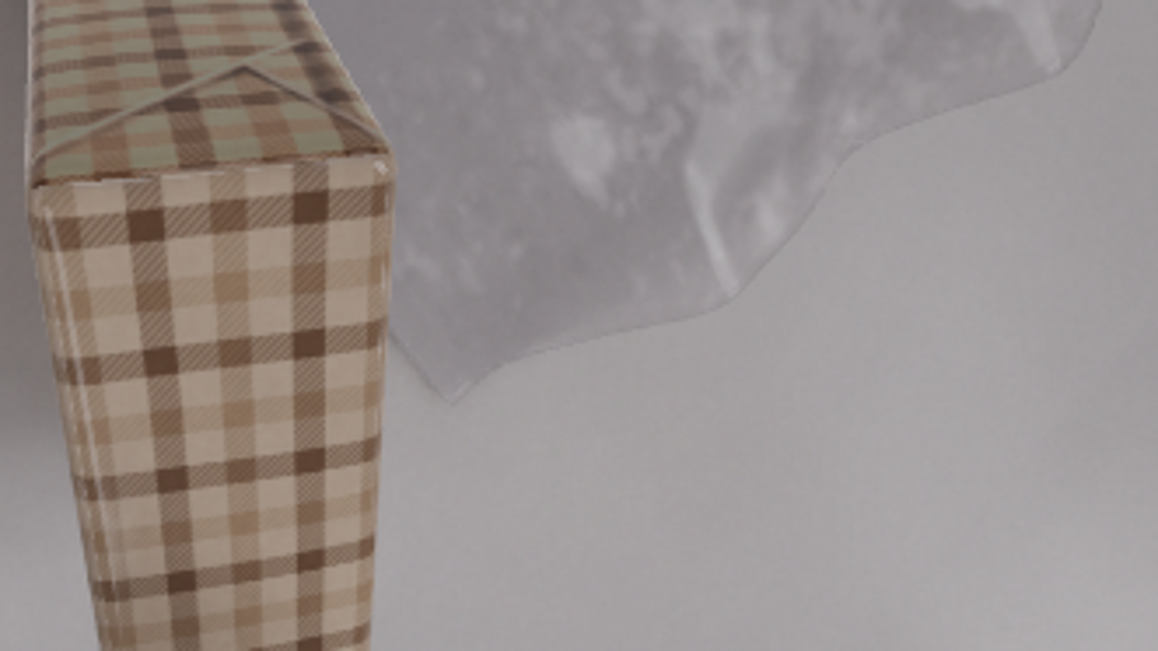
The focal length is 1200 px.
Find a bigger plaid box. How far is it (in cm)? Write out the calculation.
Pixel: (236, 498)
Endpoints: (56, 383), (384, 383)
Size in pixels = 384 - 56 = 328 px
True size ~ 3.0 cm
Distance from the camera = focal length * true size / size in pixels = 1200 * 3.0 / 328 = 11.0 cm
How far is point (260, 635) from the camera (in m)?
0.133
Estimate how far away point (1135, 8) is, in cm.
26.1
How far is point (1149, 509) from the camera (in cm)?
39.0
